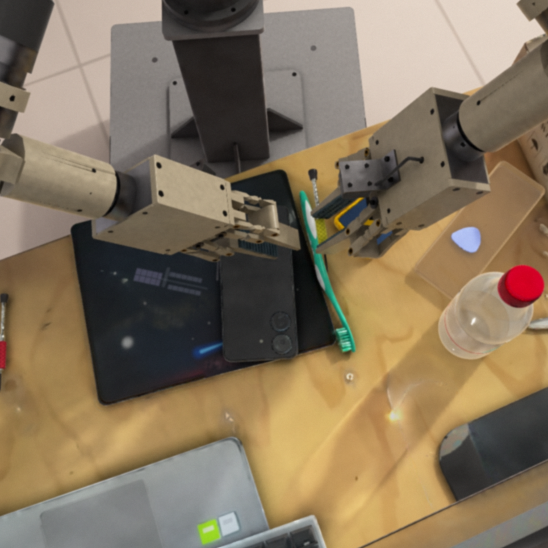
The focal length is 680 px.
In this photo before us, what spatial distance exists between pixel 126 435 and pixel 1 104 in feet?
1.35

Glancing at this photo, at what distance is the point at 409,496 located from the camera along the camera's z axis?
68.9 centimetres

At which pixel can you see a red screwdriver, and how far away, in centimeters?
(1, 363), 73.2 centimeters

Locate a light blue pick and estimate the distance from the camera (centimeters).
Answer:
(471, 234), 76.3 centimeters

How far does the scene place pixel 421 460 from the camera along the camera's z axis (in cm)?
69.9

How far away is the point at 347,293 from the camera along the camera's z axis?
2.467 feet

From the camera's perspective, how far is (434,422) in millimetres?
709

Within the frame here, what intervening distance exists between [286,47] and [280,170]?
659 millimetres

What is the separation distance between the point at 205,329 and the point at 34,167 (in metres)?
0.33

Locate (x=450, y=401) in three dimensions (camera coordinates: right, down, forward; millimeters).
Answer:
(185, 134, 715)

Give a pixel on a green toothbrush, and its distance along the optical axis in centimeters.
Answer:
(346, 344), 72.4 centimeters

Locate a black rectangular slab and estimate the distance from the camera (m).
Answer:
(252, 303), 0.738 m

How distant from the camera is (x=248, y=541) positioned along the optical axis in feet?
2.14

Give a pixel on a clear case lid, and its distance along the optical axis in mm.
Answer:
(517, 188), 779 mm

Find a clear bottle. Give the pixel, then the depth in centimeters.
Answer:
(477, 302), 60.6 centimeters

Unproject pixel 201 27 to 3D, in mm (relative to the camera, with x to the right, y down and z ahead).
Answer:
(-94, -322, 894)

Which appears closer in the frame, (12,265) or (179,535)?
(179,535)

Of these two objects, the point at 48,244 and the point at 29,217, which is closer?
the point at 48,244

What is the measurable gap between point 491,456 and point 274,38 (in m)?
0.97

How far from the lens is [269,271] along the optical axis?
748 millimetres

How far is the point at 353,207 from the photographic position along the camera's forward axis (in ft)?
2.52

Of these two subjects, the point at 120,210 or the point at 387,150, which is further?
the point at 387,150

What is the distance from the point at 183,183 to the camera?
1.704 feet
